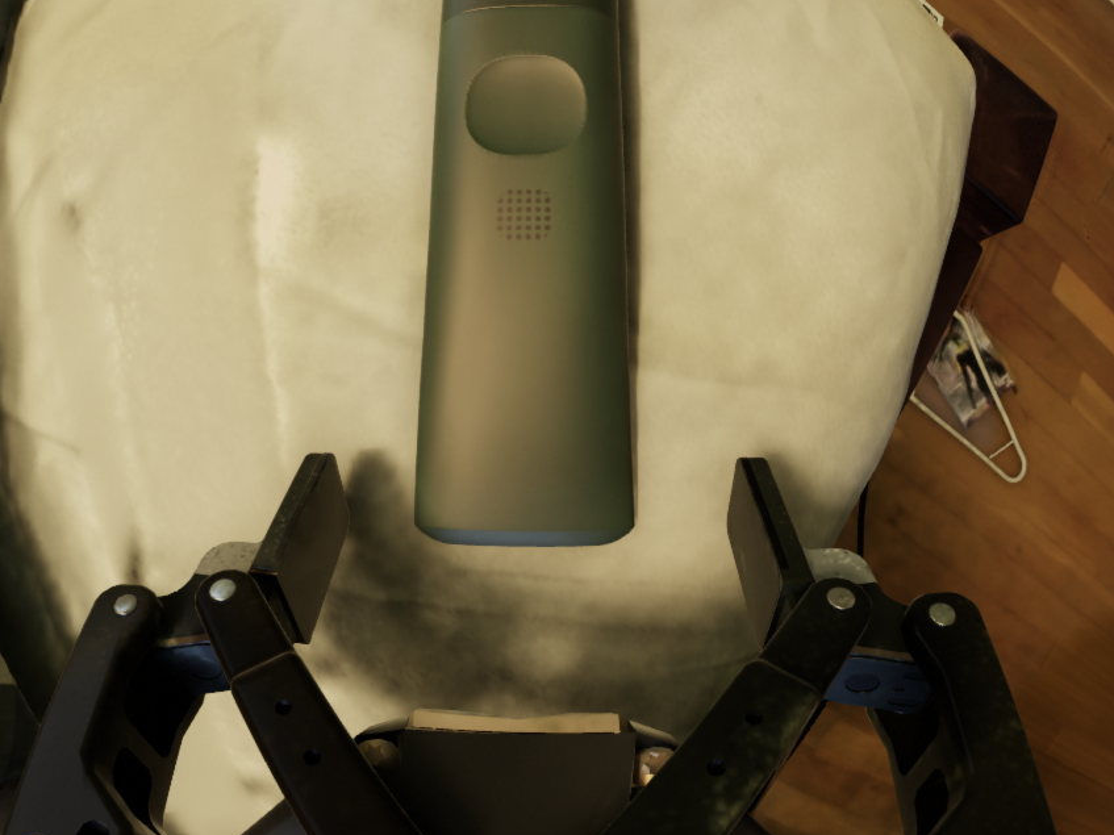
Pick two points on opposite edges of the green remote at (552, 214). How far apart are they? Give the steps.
Actual size ≈ 4.5 cm
Opposite edges: (430, 214), (624, 214)
Size in the image = 624 - 430 = 194 px
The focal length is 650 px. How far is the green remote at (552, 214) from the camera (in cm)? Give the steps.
Depth = focal length * actual size / size in the image = 650 * 4.5 / 194 = 15.1 cm
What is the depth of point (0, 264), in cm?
14.9
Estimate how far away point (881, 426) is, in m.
0.182
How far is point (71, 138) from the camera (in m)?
0.154
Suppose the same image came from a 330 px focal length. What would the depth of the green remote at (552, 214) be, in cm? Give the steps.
Depth = focal length * actual size / size in the image = 330 * 4.5 / 194 = 7.7 cm
